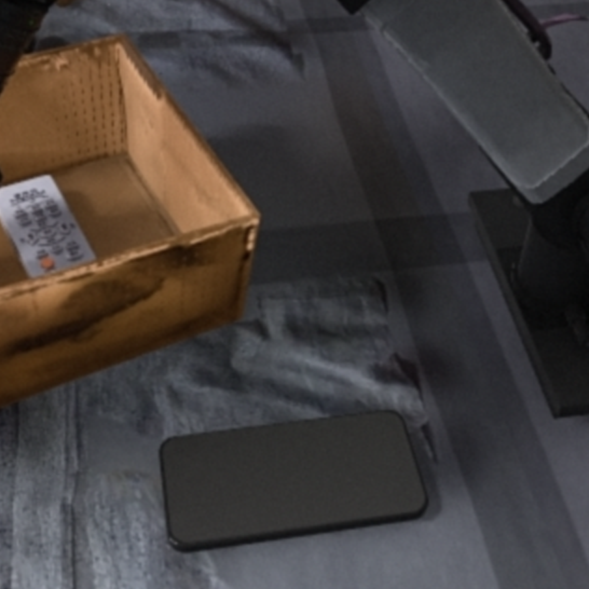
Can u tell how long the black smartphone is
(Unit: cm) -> 15.4 cm
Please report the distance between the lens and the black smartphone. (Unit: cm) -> 62.0 cm
